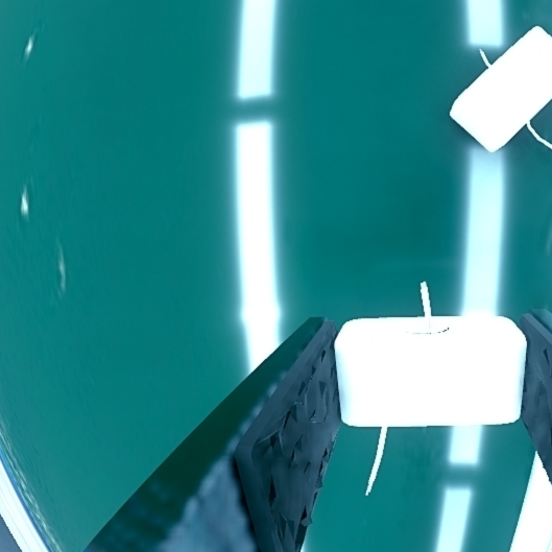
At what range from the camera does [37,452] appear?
212mm

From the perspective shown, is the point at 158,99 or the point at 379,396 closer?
the point at 379,396

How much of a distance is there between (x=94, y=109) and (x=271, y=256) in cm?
10.3

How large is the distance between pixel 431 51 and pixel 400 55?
10mm

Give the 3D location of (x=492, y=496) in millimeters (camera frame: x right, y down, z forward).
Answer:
(86, 88, 131)

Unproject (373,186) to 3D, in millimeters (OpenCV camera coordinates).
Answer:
(30, -30, 129)

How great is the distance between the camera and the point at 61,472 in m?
0.208

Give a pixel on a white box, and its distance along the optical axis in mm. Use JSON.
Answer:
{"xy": [397, 379], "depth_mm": 73}

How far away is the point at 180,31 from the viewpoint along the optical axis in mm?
140

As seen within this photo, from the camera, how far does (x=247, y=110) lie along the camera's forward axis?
137mm

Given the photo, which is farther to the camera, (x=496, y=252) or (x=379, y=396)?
(x=496, y=252)

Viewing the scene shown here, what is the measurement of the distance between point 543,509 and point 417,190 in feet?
0.457

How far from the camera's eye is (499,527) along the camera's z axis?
0.434 ft

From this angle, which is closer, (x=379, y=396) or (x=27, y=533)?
(x=379, y=396)

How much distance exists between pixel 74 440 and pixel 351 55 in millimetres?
219

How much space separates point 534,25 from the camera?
0.102 meters

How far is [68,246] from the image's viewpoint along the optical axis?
0.172 meters

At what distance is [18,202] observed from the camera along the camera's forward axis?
179 millimetres
